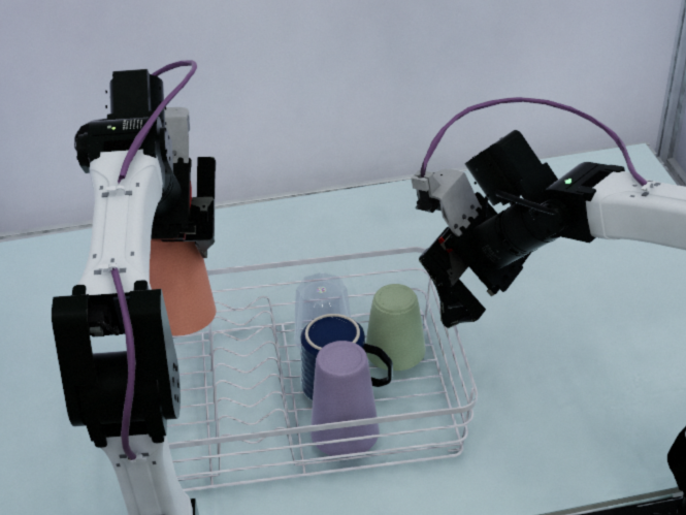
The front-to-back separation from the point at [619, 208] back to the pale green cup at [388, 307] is 0.32 m.
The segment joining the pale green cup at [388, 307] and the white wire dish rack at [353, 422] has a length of 0.20 m.
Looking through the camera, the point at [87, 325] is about 0.92 m away.
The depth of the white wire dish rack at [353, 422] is 1.29 m.
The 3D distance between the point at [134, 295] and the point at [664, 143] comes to 1.26 m.
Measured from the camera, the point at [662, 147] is 1.93 m away.
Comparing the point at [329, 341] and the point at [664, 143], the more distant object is the point at [664, 143].
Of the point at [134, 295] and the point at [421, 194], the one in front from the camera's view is the point at [134, 295].
